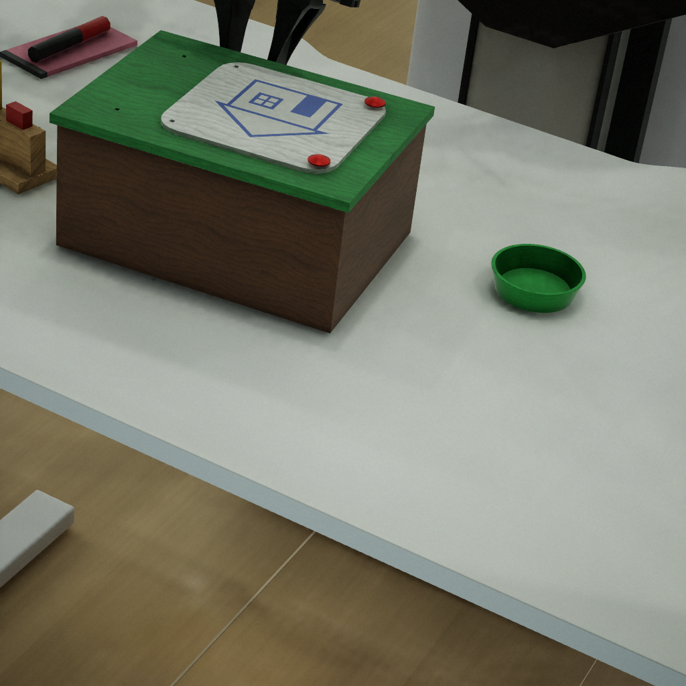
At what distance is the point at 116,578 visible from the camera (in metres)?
2.057

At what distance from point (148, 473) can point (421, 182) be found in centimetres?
92.9

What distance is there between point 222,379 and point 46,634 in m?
0.913

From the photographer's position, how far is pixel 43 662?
1.932 metres

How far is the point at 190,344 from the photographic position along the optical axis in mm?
1183

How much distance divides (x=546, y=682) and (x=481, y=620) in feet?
0.390

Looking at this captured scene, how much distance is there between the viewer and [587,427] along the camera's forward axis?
45.33 inches

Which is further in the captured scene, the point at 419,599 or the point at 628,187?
the point at 419,599

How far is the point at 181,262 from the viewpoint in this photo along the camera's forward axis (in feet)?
4.034

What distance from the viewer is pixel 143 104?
1.229 m

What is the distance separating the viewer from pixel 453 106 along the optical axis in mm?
1533

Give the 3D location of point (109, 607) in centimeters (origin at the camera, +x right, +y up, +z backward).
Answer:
(-27.8, -31.4, -201.6)

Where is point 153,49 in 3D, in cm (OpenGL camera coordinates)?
(-14.6, 22.6, -130.6)

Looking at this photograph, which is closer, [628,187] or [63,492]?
[628,187]

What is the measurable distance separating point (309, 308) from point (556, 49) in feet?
2.410

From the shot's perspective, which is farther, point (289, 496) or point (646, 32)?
point (646, 32)

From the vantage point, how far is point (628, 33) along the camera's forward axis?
1.853 meters
